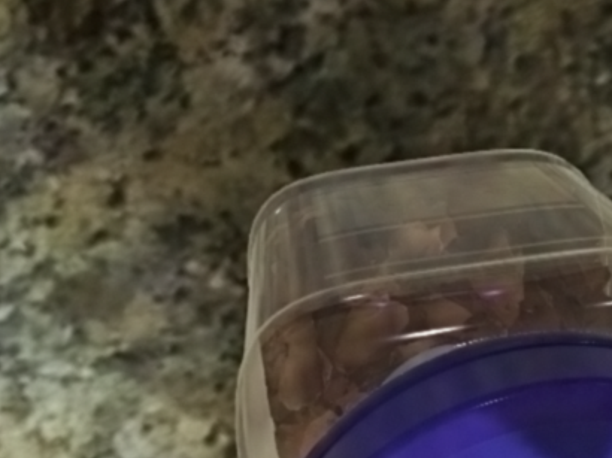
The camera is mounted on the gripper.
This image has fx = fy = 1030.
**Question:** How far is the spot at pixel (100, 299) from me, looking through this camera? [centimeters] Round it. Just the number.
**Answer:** 34

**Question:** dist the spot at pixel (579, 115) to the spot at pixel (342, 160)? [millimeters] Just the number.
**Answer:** 78

